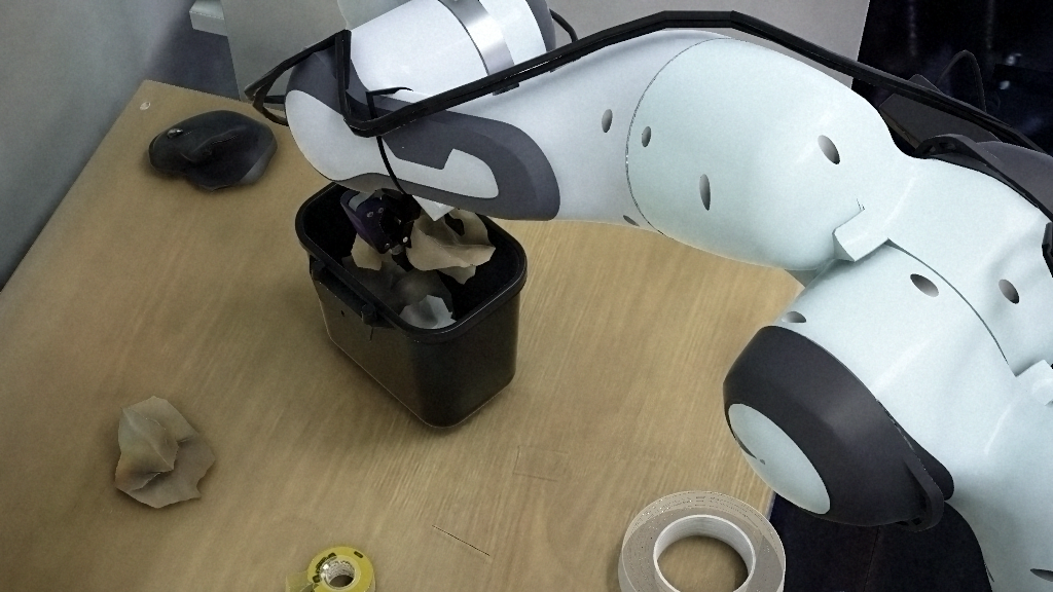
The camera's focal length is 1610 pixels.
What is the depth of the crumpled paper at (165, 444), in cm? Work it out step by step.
Real size ≈ 9.1 cm
Edges: (161, 506), (169, 404)
Size in the image = √((169 − 161)² + (506 − 404)²) = 102 px
Distance from the camera = focal length × real size / size in the image = 1610 × 9.1 / 102 = 143.6 cm
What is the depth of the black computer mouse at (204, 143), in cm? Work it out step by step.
Real size ≈ 10.8 cm
Edges: (164, 129), (266, 167)
Size in the image = √((266 − 164)² + (167 − 129)²) = 109 px
Distance from the camera = focal length × real size / size in the image = 1610 × 10.8 / 109 = 159.5 cm
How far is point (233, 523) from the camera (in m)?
1.360
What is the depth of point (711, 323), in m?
1.489
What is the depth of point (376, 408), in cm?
143.2
